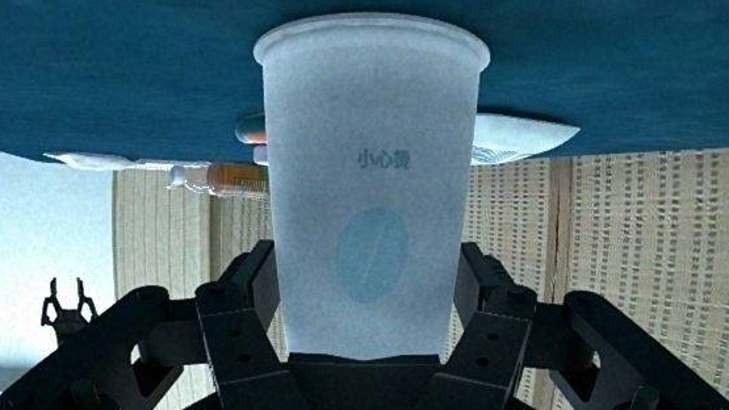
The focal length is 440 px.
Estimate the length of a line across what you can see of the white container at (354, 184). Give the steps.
True span ≈ 5.7 cm
Endpoints: (269, 181), (467, 190)
Span in pixels = √((467 - 269)² + (190 - 181)²) = 198 px
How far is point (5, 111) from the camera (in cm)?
22.5
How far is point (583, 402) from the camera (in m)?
0.089
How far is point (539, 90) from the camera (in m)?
0.184
